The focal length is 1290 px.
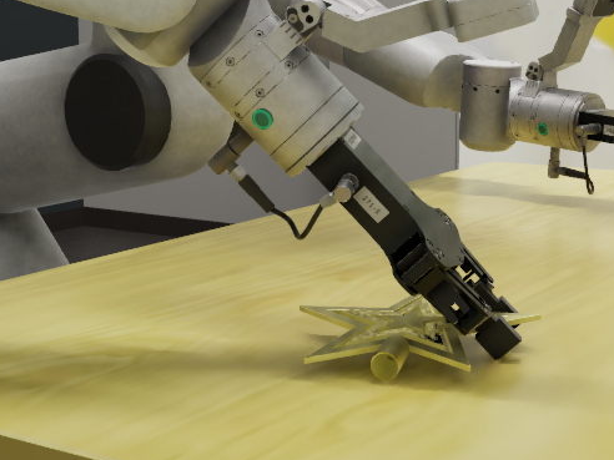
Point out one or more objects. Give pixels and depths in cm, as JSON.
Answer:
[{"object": "gold star ornament", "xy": [402, 332], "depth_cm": 71.3}]

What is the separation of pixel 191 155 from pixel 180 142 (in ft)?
0.07

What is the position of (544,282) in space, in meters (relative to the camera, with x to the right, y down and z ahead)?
(0.166, 0.036, 0.900)

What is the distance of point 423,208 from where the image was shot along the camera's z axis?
0.73 metres

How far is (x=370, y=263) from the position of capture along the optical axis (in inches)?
38.12

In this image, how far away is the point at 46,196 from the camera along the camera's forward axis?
4.051ft

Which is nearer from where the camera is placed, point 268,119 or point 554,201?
point 268,119

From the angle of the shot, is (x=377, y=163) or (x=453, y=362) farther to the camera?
(x=377, y=163)

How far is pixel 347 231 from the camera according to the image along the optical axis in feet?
3.61

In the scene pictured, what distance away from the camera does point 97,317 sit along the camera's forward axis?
817 mm

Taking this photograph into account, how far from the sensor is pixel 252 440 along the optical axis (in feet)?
1.94

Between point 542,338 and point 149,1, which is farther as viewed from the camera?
point 542,338

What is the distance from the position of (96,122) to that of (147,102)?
6.0 cm

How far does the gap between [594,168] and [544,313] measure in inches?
27.36

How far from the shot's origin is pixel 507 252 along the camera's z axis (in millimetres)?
1004

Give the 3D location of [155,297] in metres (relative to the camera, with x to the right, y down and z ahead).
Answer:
(-0.101, 0.045, 0.869)

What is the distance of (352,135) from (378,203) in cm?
4.6

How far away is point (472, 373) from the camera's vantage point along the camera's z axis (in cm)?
68.8
